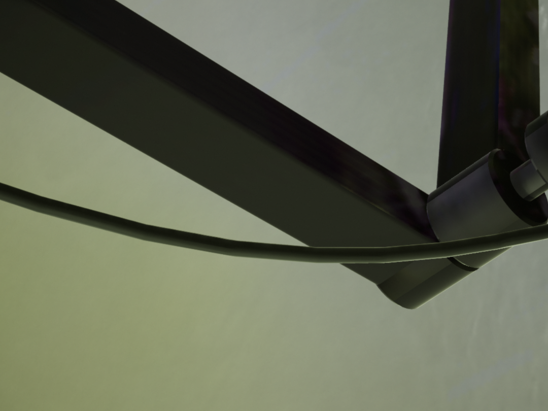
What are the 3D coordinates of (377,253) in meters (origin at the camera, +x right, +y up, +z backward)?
(0.025, -0.012, -0.387)

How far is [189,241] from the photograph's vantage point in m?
0.370

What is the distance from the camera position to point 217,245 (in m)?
0.372

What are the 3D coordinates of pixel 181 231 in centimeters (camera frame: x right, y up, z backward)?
(-2.1, -0.6, -37.1)

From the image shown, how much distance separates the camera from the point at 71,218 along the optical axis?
0.363m

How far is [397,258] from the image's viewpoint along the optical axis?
0.390 m

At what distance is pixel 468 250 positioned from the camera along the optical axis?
15.70 inches

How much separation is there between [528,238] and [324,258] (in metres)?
0.058

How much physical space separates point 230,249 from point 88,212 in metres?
0.034

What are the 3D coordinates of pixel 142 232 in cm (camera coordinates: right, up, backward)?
(-3.0, -0.6, -36.7)

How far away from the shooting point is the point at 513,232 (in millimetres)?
406

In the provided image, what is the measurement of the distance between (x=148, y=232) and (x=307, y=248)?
39 mm

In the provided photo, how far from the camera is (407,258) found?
391 mm

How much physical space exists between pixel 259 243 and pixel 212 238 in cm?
1.1

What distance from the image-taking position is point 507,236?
40.4cm

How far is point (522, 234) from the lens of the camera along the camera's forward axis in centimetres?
40.6

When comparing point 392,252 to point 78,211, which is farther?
point 392,252

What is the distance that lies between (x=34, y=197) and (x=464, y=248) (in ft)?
0.352

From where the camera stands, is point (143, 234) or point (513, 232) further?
point (513, 232)

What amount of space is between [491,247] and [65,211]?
0.108 metres

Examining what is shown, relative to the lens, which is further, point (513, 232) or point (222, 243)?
point (513, 232)
